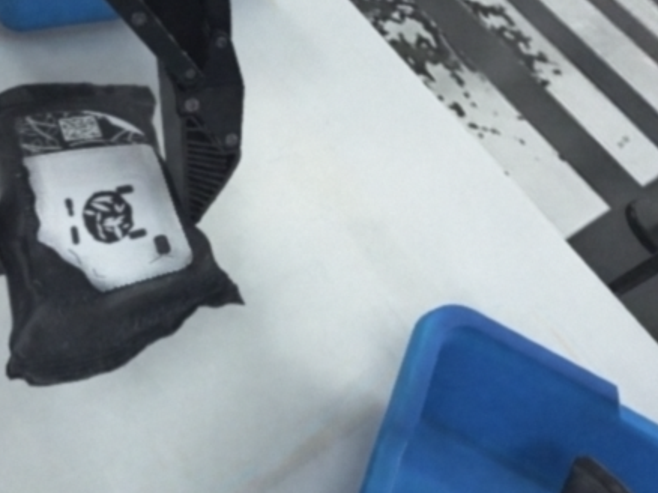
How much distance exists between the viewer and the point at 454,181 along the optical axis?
17.71 inches

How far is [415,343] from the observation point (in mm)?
237

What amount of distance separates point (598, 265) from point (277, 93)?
1.67 metres

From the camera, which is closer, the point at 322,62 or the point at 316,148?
the point at 316,148

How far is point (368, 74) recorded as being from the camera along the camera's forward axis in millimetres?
492

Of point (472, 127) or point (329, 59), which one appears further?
point (472, 127)

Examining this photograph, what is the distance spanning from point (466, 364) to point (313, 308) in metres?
0.10

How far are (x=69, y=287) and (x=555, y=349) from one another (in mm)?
338

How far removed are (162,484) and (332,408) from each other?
0.10 meters

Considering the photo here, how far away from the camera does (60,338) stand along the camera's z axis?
176 mm

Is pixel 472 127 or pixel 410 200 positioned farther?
pixel 472 127

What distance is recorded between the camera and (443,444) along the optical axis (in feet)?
0.98

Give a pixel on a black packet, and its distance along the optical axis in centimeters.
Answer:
[96, 206], 19.9 centimeters

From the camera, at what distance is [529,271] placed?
421 mm

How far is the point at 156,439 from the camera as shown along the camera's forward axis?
9.51 inches

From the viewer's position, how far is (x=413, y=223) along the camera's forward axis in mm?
399

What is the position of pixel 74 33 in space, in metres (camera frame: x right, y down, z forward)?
(-0.188, -0.157, 0.373)

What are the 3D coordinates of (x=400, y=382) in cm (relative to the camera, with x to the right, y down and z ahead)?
(3.2, 6.1, 22.4)
